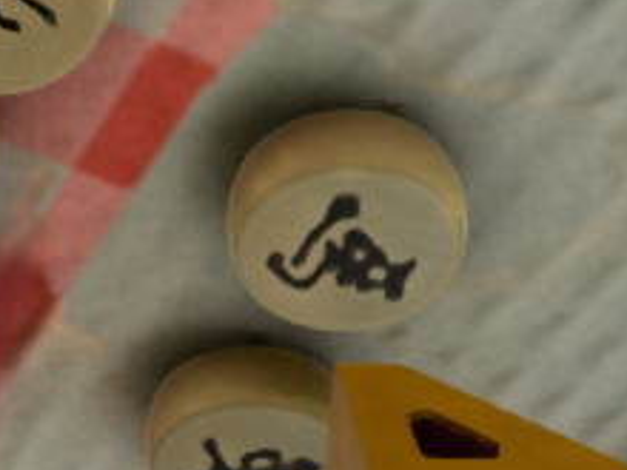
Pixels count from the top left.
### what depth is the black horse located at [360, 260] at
18.0 centimetres

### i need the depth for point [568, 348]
20.7 centimetres

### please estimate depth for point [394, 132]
17.6 centimetres

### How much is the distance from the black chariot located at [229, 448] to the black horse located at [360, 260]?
3.5 centimetres

